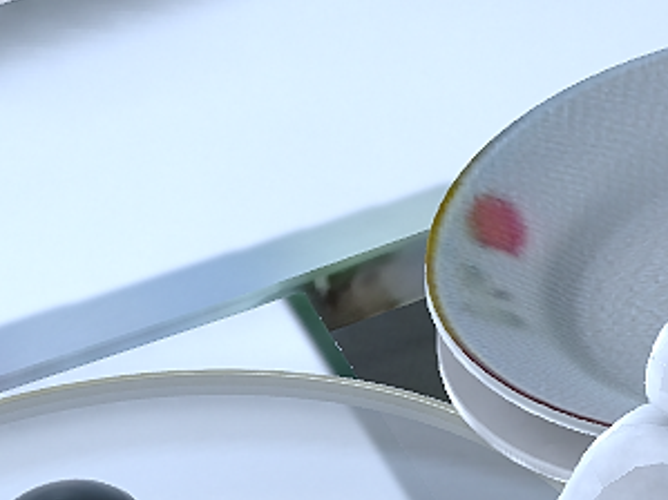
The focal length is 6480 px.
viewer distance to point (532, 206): 1.82m
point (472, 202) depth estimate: 1.81m
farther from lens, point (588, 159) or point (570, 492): point (588, 159)
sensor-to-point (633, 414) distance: 1.61m
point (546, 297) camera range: 1.79m
